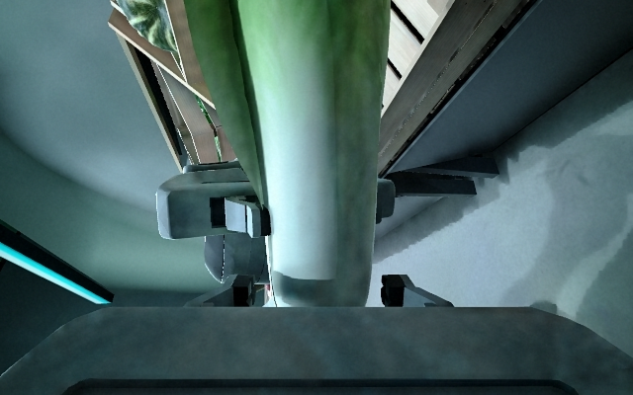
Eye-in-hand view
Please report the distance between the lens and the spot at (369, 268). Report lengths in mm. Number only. 168
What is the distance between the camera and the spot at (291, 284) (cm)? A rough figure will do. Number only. 16
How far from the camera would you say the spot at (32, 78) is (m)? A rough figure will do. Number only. 1.06
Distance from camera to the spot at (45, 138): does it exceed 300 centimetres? No
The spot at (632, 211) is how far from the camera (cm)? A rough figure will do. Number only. 50
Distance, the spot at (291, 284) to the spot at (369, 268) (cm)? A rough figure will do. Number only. 5
